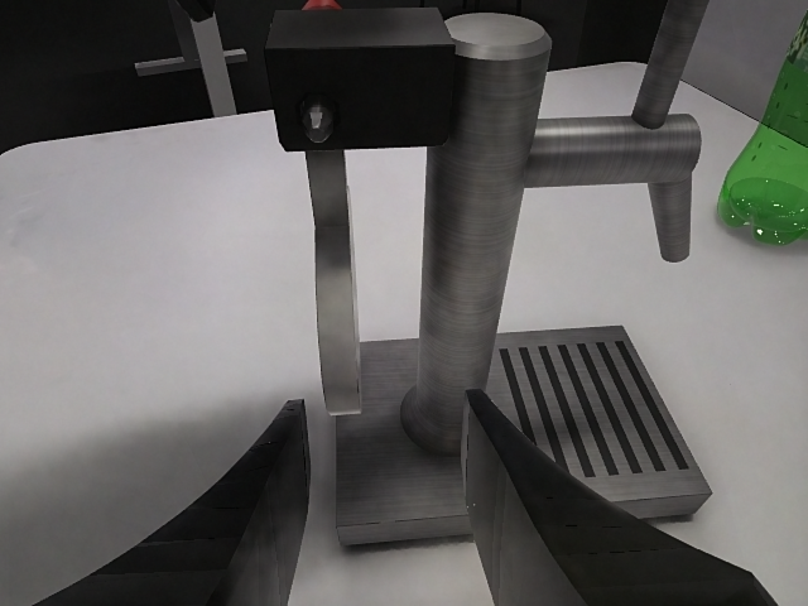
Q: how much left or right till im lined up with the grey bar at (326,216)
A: 1.4 cm left.
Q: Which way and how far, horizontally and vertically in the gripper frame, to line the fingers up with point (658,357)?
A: 13.6 cm right, 4.9 cm down.
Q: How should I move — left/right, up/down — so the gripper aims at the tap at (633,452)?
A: 9.5 cm right, 5.6 cm down.
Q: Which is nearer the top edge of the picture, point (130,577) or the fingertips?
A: The fingertips.
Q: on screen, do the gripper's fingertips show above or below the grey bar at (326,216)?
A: Below.
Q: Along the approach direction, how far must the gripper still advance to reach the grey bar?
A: Approx. 3.3 cm.
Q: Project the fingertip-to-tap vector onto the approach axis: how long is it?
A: Approx. 6.0 cm.
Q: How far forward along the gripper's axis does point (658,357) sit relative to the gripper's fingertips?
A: Approx. 12.4 cm.
